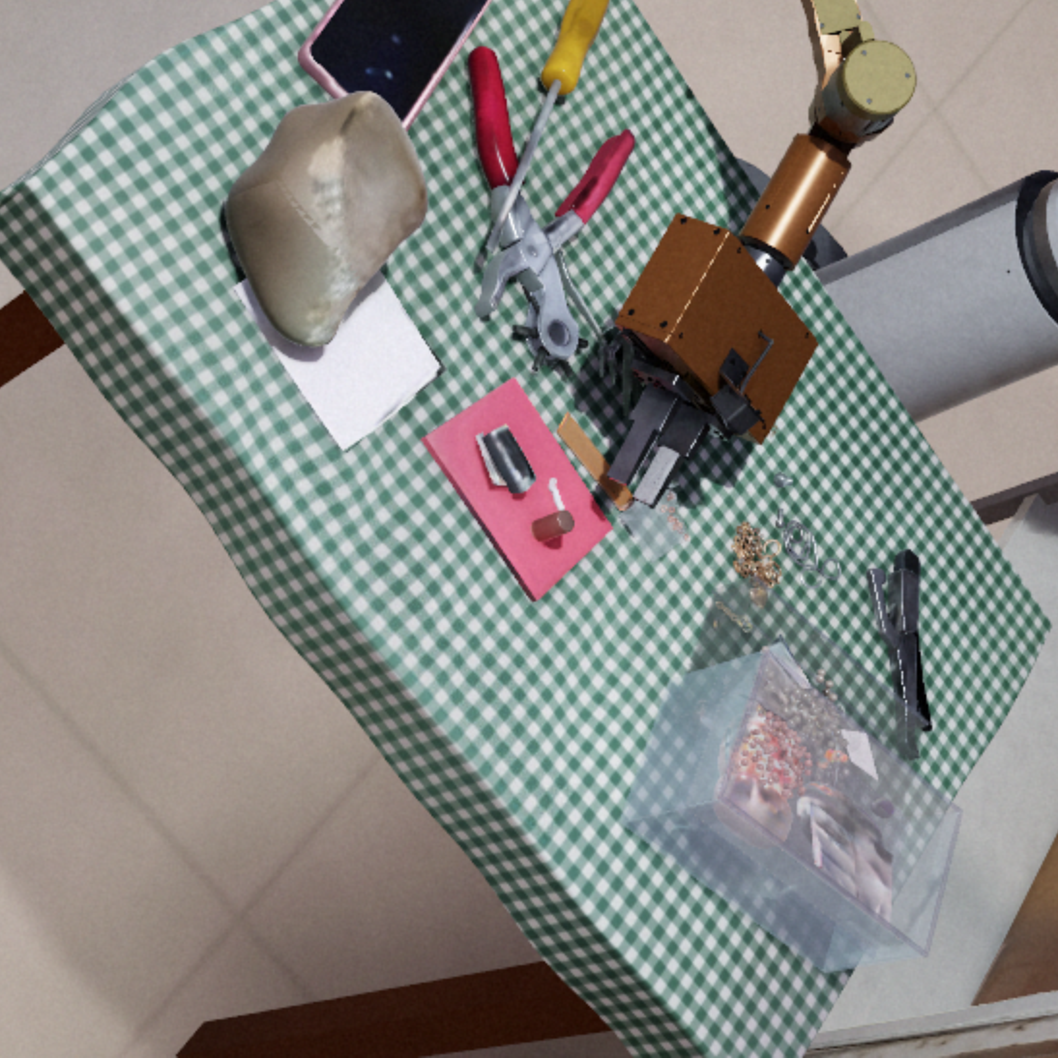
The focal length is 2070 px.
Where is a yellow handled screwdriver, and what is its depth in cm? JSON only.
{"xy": [571, 49], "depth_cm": 142.6}
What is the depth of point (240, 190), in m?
1.19
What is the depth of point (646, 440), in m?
1.31
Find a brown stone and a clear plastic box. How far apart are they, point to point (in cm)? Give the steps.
Brown stone: at (352, 205), depth ≈ 117.9 cm
Clear plastic box: at (853, 865), depth ≈ 130.7 cm
Offset across the image ≈ 49.6 cm
Depth offset = 130.7 − 117.9 = 12.8 cm
Distance = √(offset across the image² + depth offset²) = √(49.6² + 12.8²) = 51.2 cm
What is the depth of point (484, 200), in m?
1.37
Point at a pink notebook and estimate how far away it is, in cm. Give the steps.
Pixel: (459, 441)
Edge pixels: (467, 408), (573, 566)
Size in the image = √((573 − 467)² + (566 − 408)²) = 190 px
True size ≈ 12.2 cm
Distance = focal length × true size ÷ size in the image = 2070 × 12.2 ÷ 190 = 132.9 cm
